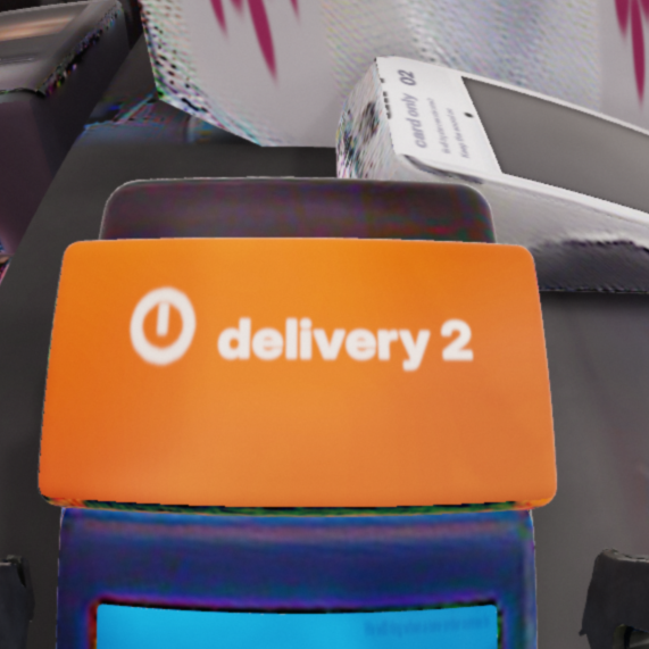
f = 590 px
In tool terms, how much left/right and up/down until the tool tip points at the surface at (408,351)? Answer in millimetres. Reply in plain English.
You'd go 15 mm to the right and 37 mm up.
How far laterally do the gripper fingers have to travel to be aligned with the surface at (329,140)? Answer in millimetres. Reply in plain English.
About 10 mm to the right.
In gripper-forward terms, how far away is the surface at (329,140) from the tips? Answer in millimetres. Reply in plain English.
164 mm along the approach axis.
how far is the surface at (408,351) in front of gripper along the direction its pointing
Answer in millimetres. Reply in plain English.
13 mm ahead.
